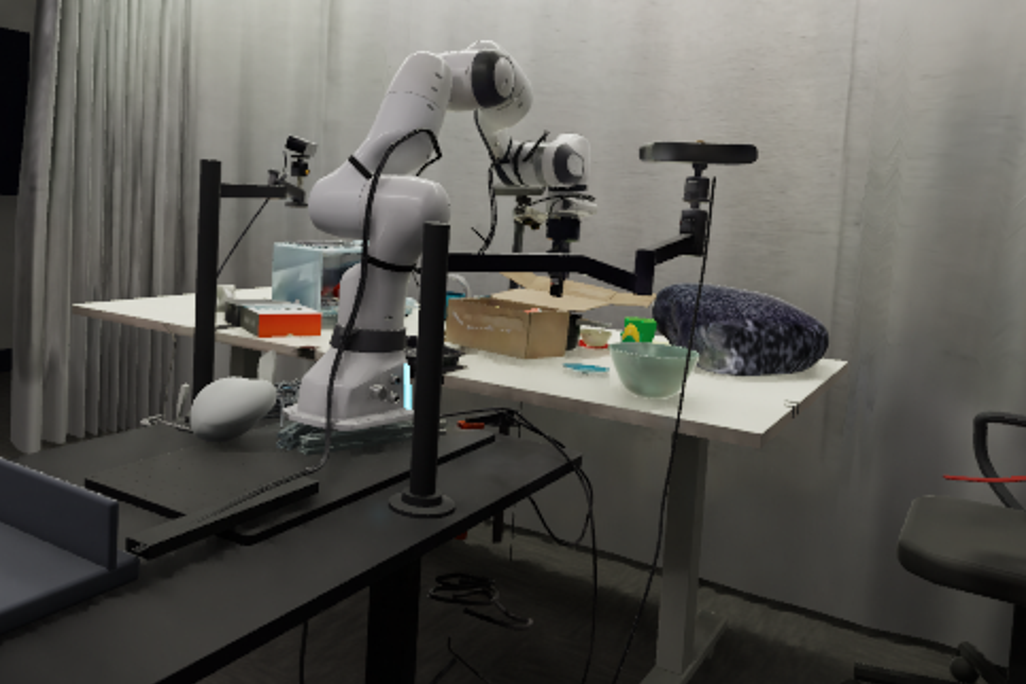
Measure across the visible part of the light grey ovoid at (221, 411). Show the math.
Actual span ≈ 14.3 cm
Edge pixels: (191, 428), (275, 382)
Span in the image = √((275 − 191)² + (428 − 382)²) = 96 px
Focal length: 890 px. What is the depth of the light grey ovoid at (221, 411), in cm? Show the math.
Distance = focal length × actual span ÷ span in the image = 890 × 14.3 ÷ 96 = 132.6 cm
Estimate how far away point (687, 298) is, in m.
2.014
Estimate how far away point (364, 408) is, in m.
1.383
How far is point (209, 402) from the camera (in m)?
1.351
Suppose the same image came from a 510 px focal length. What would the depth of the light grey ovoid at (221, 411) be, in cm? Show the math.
Distance = focal length × actual span ÷ span in the image = 510 × 14.3 ÷ 96 = 76.0 cm
